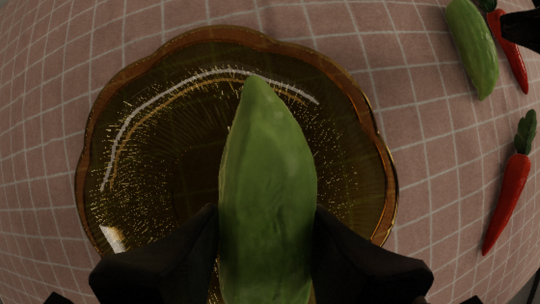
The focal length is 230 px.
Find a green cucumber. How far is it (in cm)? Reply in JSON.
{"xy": [268, 211], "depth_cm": 8.9}
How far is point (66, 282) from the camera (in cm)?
18.6
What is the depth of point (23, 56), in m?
0.20
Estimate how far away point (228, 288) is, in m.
0.09
